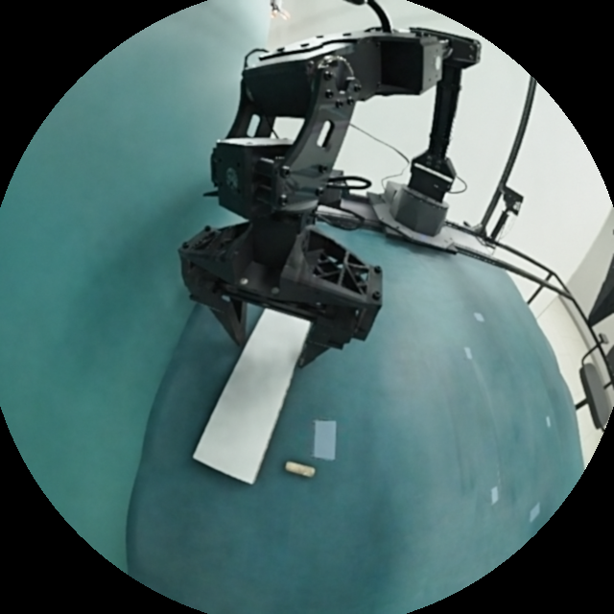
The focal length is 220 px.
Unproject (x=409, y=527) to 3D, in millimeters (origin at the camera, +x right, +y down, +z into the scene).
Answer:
(93, 201, 115)

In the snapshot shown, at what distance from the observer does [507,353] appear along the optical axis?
0.261 metres

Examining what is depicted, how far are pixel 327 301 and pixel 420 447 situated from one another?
0.596 ft

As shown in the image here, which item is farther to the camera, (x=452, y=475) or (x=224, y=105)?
(x=224, y=105)

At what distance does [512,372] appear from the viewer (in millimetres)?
235

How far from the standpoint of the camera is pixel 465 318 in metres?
0.303

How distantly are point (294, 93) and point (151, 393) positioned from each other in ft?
0.831

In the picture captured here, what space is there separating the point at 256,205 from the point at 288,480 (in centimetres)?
19.9

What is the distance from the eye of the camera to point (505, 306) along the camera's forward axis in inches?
13.57

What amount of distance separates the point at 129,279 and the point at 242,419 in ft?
0.540

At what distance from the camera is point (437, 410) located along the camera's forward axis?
0.654ft

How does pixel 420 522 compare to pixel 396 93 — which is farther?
pixel 420 522

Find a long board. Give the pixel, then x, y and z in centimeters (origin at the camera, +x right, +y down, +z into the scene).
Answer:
[240, 426], at (-5.5, 9.9, 16.1)

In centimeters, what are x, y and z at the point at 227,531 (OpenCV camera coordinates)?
(-6.5, 18.4, 10.7)

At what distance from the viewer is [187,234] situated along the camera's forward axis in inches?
10.04

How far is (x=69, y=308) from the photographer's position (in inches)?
3.62

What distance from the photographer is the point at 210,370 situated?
20.6cm

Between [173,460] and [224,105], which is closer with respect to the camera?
[173,460]
